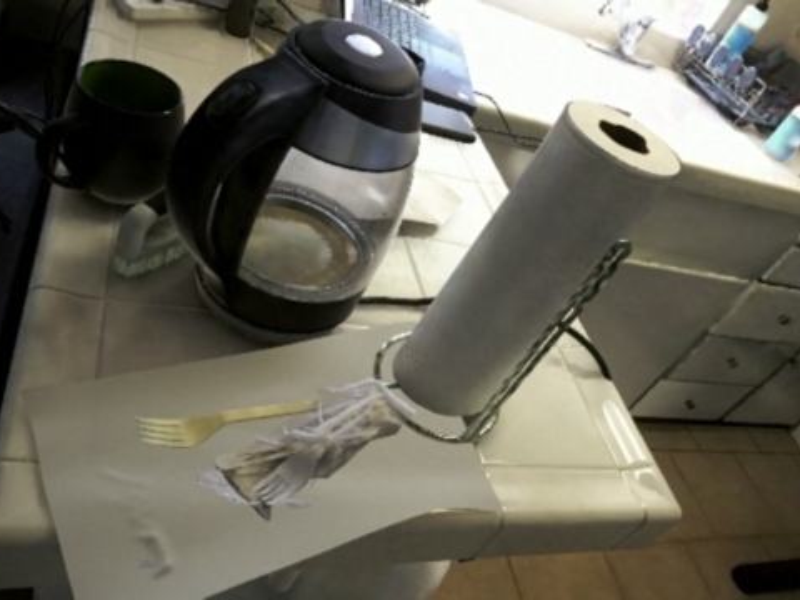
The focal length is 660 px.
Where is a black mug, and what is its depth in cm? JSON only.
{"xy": [117, 99], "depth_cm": 62.9}
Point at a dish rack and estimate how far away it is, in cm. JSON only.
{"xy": [720, 95], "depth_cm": 184.7}
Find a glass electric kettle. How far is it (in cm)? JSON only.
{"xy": [324, 110], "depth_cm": 44.4}
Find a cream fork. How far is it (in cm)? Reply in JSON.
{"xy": [200, 425], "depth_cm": 48.1}
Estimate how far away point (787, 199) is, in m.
1.510
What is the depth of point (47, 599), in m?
0.890
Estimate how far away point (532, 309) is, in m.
0.488
